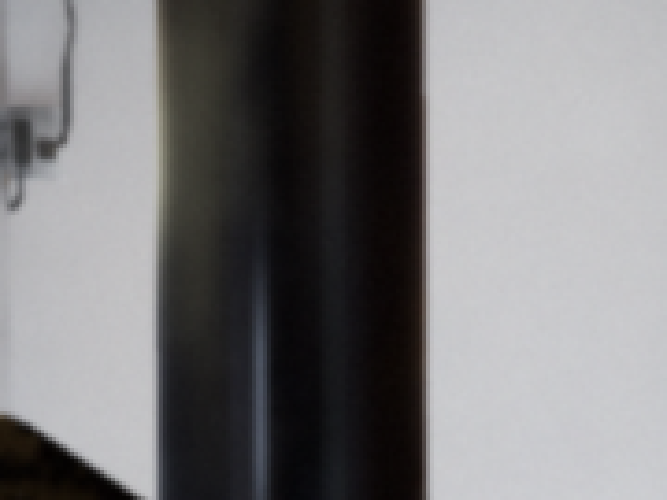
Relative to the camera, the surface at (220,16) sits at a depth of 9.7 inches.
Between the surface at (290,368) and the surface at (250,90), the distance is 1.5 inches.
Seen from the camera, the surface at (368,61) lies at a depth of 9.7 inches.
The depth of the surface at (290,368) is 9.4 inches.
